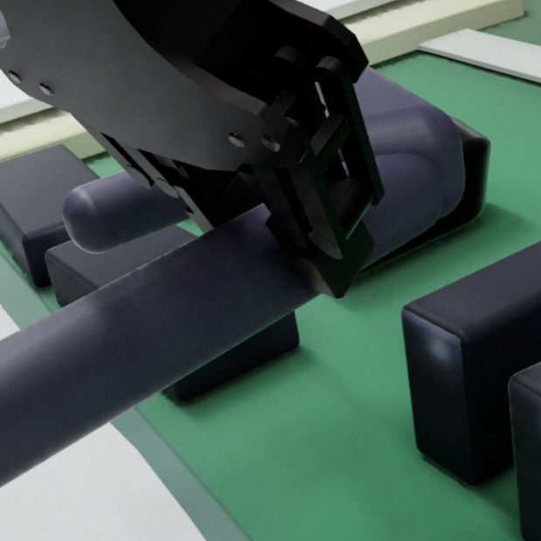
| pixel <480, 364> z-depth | 366 mm. |
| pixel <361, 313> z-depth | 513 mm. |
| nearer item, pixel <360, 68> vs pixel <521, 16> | Pixel <360, 68>. |
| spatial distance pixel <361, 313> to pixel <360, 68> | 309 mm. |
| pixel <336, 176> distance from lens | 245 mm. |
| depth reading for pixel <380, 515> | 382 mm. |
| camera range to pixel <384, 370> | 466 mm. |
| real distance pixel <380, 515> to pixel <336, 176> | 174 mm. |
